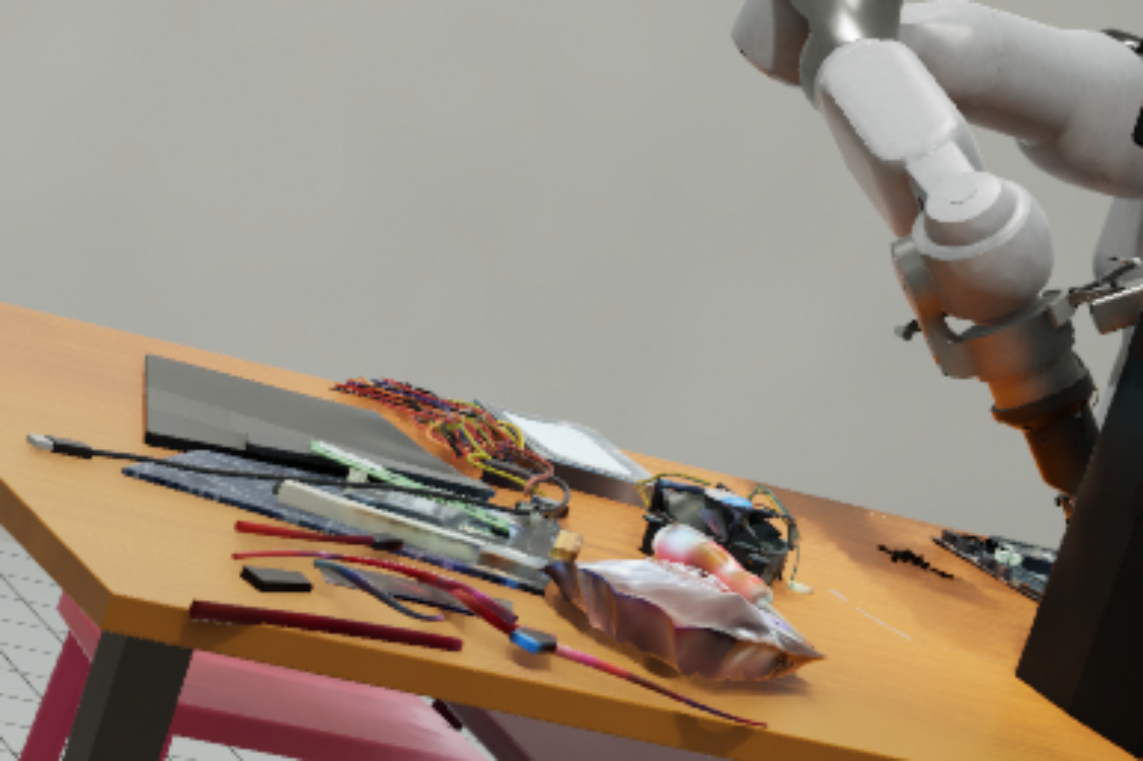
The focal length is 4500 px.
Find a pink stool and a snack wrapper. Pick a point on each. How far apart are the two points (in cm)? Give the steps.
Pink stool: at (291, 712), depth ≈ 332.6 cm
Snack wrapper: at (676, 608), depth ≈ 262.3 cm
Offset across the image ≈ 27.3 cm
Depth offset = 332.6 − 262.3 = 70.3 cm
Straight-line distance = √(offset across the image² + depth offset²) = √(27.3² + 70.3²) = 75.4 cm
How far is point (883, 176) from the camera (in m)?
3.09
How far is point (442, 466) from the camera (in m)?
2.97
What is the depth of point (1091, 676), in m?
2.87
